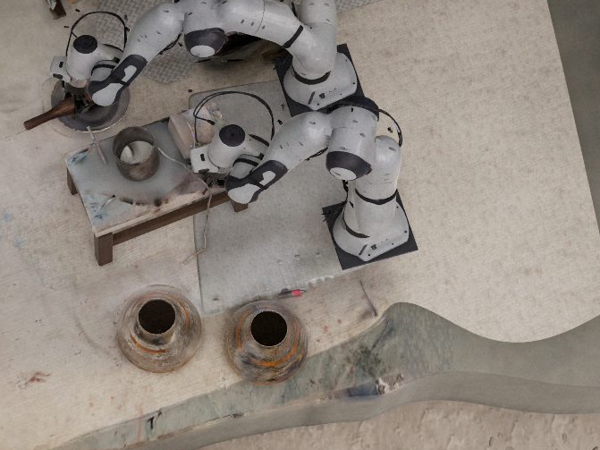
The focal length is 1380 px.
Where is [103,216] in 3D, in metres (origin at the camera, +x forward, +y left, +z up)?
(3.938, 0.562, 0.026)

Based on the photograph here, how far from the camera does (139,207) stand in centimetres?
396.7

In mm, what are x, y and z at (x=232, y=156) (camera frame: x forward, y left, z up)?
(3720, 183, 185)

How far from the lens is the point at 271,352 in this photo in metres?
3.991

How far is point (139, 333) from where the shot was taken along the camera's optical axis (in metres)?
3.978

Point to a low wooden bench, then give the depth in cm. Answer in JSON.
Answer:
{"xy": [105, 243], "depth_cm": 403.2}

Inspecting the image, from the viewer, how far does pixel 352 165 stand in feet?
11.144

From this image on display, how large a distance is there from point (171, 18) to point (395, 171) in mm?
786

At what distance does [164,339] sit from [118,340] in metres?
0.179

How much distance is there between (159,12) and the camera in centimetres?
379.8

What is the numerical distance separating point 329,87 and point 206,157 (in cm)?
54.1

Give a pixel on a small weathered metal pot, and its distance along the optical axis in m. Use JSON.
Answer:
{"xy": [165, 321], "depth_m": 4.124}

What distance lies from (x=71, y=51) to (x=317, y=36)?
73.6 cm

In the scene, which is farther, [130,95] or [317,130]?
[130,95]

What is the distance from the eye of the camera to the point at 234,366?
13.370 feet

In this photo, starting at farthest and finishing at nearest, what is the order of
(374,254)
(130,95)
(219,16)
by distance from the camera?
(130,95) > (374,254) > (219,16)

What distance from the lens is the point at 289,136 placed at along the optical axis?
11.444 ft

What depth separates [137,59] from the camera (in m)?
3.892

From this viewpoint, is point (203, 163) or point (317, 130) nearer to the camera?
point (317, 130)

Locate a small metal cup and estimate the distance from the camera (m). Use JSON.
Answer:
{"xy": [139, 165], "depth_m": 3.881}
